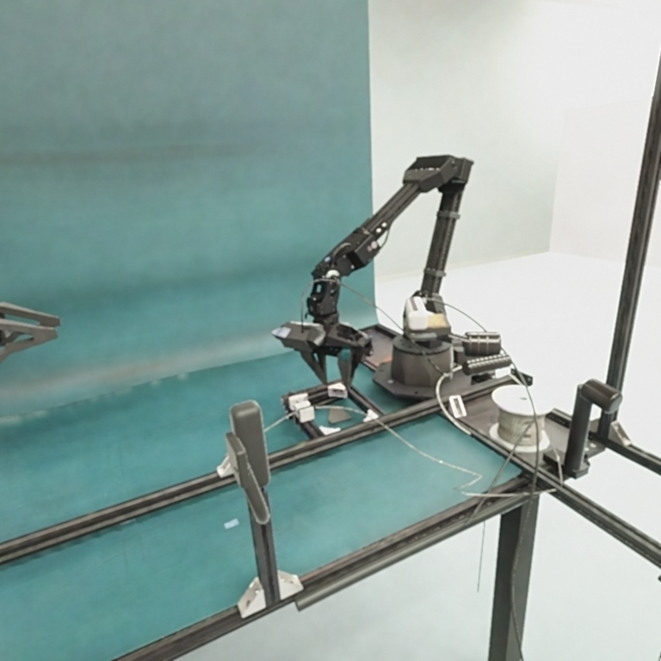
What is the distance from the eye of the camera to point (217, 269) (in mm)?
1148

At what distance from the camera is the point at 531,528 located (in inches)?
35.57

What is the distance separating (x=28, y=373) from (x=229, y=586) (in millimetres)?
756

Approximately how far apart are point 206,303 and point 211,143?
1.262 ft

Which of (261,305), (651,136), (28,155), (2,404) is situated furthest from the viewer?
(261,305)

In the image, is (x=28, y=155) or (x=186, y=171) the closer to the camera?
(x=28, y=155)

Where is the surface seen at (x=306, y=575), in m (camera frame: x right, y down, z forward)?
(-0.030, 0.305, 0.564)

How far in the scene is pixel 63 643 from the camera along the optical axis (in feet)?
1.61

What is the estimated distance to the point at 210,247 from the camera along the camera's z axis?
112.6 centimetres

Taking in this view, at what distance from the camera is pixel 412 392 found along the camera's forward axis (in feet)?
2.96

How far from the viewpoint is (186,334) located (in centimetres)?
115.7

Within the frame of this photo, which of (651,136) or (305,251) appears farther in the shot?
(305,251)

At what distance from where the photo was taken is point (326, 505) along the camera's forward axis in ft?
2.19

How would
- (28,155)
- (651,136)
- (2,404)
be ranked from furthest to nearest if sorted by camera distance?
(2,404) → (28,155) → (651,136)

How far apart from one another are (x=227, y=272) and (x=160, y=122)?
0.37 metres

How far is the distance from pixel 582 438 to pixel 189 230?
923 mm

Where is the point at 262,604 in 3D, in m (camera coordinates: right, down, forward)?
(-0.077, 0.314, 0.518)

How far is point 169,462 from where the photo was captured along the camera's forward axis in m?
0.79

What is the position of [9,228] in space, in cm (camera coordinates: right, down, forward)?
(-66.0, -21.0, 93.1)

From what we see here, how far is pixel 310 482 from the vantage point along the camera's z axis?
2.364 feet

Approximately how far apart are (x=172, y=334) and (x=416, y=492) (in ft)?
2.42

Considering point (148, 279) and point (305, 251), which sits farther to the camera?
point (305, 251)

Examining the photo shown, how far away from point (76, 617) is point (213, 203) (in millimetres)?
864
